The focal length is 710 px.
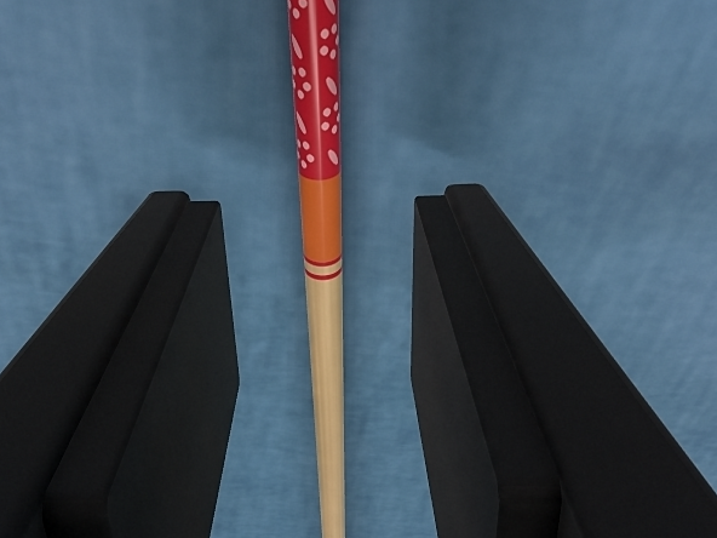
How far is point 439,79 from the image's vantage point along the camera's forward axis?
3.63 inches

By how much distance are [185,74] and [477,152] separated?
0.133 feet

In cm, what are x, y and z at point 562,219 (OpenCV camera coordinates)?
(3.1, -0.7, 10.7)

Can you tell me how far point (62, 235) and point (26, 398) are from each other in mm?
72

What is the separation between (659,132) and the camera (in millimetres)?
98

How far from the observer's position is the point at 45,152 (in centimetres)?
9.8

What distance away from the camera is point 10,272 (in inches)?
4.36

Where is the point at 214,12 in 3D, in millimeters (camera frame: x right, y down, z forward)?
(-17, -31, 86)

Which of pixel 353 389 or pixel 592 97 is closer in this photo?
pixel 592 97

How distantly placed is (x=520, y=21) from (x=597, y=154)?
0.023 metres

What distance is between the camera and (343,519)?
14.9 centimetres

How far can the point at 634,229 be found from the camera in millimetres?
108

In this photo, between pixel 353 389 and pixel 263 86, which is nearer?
pixel 263 86

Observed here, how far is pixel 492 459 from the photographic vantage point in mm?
37

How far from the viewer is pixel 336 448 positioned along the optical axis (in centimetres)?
13.2

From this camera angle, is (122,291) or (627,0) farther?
(627,0)

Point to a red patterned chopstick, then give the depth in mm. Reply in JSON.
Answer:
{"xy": [320, 146], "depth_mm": 91}
